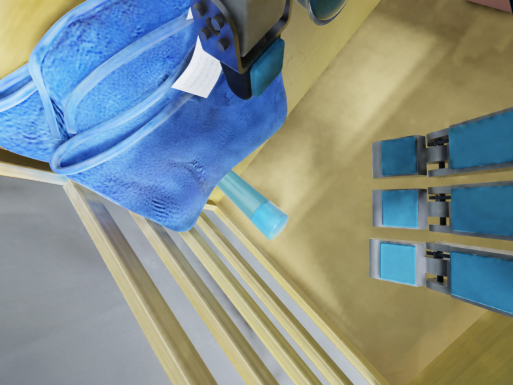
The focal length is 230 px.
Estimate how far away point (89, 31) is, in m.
0.131
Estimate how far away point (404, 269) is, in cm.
13.3
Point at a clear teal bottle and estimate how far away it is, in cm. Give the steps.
Location: (249, 204)
Edge pixels: (233, 203), (250, 184)
Apparent span = √((250 - 233)² + (203 - 184)²) = 25 px
True span ≈ 3.5 cm
Distance from the camera = focal length · true span / apparent span = 230 · 3.5 / 25 = 32.2 cm
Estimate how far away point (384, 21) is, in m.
0.367
